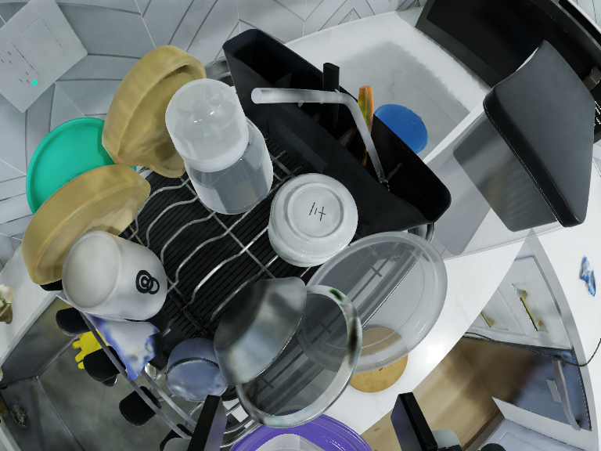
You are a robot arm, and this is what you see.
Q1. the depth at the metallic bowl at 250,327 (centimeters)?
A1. Roughly 18.9 centimeters.

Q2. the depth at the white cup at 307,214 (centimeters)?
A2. Around 21.7 centimeters.

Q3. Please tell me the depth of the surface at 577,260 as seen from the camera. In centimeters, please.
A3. 39.8 centimeters, roughly.

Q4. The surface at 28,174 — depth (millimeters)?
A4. Maybe 160 millimeters.

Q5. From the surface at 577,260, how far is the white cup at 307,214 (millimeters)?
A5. roughly 749 millimeters

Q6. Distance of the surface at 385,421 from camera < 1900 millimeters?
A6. yes

